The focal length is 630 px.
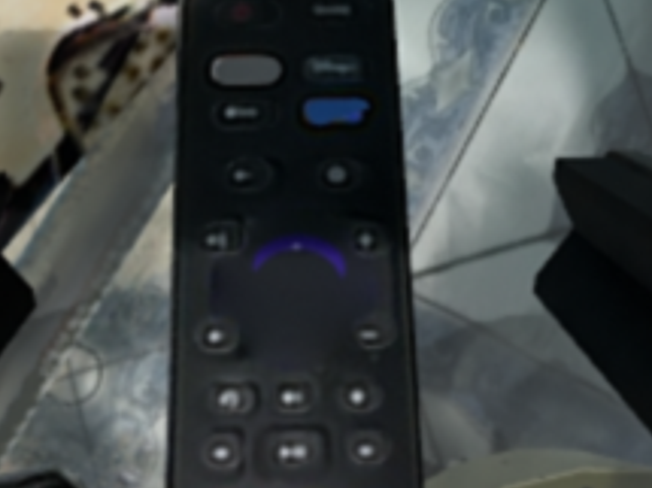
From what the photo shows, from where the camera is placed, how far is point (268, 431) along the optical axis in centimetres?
11.9

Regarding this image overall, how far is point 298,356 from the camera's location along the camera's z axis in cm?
12.4

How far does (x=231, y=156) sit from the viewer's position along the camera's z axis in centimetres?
13.4

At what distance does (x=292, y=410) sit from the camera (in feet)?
0.395

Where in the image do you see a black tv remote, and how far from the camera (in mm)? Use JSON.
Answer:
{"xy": [316, 268], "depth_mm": 129}

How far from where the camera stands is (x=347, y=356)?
12.4 centimetres

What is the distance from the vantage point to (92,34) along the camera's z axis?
0.154 metres

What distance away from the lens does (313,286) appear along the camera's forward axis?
0.128m

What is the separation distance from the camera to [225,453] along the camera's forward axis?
0.385 ft
